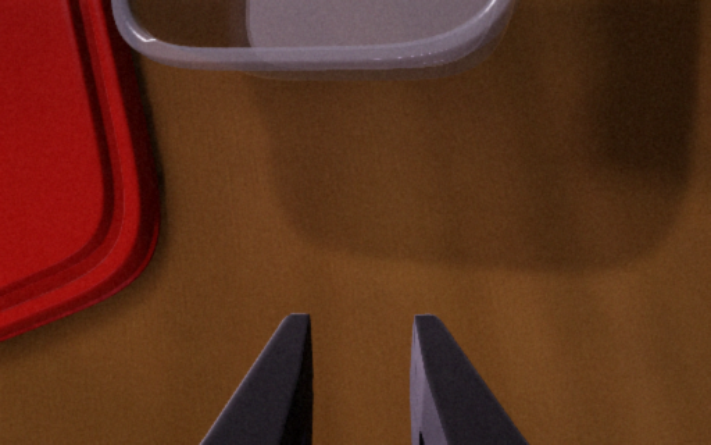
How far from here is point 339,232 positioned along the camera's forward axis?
234 millimetres

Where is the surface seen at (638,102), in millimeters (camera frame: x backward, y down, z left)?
(-212, -33, -77)

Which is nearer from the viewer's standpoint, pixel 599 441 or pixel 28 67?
pixel 599 441

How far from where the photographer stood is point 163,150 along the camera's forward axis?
0.260 metres

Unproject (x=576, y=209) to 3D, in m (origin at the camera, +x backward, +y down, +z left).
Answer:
(-0.212, -0.004, -0.060)

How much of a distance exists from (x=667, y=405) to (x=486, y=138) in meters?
0.086

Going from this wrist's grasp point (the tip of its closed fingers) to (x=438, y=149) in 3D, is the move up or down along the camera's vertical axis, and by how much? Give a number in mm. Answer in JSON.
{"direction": "up", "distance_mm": 38}

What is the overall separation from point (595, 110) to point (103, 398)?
17.5cm

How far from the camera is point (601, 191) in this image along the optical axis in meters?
0.211

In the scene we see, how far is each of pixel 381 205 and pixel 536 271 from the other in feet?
0.162

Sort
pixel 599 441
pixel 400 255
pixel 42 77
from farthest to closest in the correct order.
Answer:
pixel 42 77, pixel 400 255, pixel 599 441

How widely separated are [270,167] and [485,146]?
0.223 feet

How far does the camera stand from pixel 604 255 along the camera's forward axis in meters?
0.207

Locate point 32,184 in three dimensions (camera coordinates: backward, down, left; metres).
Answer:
(-0.266, -0.013, 0.110)

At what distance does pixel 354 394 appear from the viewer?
0.733 feet

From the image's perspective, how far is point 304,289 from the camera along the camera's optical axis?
23.4cm

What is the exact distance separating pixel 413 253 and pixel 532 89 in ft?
0.189

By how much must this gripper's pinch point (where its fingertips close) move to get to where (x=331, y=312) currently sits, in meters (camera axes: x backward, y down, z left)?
(-0.123, 0.009, 0.008)

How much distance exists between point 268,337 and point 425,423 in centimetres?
15.3

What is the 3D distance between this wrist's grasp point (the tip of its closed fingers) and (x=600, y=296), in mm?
118

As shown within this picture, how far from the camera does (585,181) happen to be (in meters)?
0.213

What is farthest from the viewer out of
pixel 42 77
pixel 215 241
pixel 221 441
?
pixel 42 77

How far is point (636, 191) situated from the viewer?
8.18 inches

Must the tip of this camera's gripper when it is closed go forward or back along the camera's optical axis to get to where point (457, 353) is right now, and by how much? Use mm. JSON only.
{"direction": "back", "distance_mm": 17}

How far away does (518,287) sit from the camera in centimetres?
21.3

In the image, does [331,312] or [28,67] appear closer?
[331,312]

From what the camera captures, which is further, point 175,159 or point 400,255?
point 175,159
